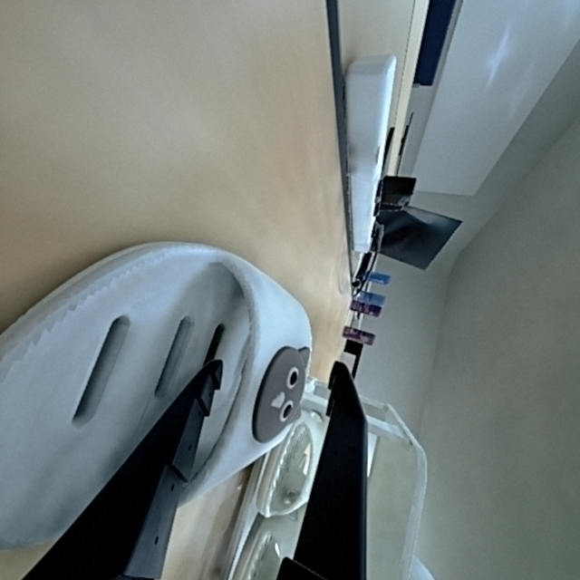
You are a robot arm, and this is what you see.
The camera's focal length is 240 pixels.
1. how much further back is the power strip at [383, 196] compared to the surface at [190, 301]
approx. 290 mm
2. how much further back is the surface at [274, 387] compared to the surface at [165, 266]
approx. 20 mm
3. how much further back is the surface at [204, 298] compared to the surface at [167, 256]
approx. 32 mm
